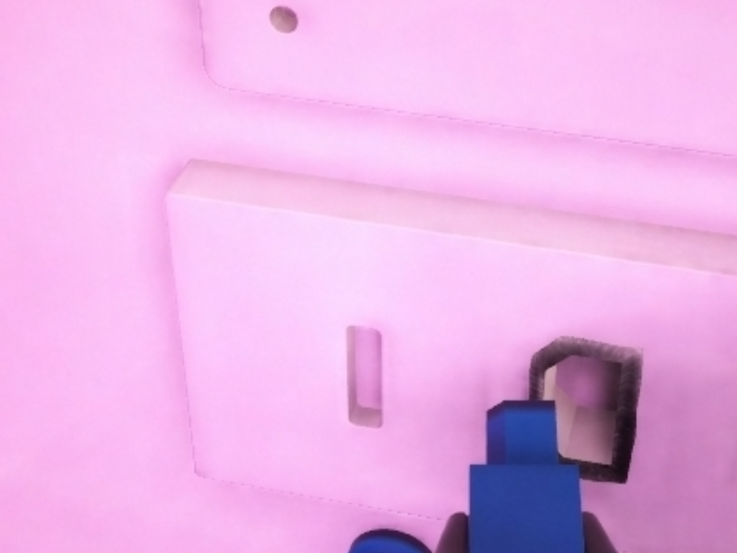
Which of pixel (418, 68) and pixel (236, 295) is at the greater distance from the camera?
pixel (236, 295)
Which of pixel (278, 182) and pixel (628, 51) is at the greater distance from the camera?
pixel (278, 182)
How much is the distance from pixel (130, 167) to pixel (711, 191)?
76 mm
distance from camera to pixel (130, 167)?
203 mm
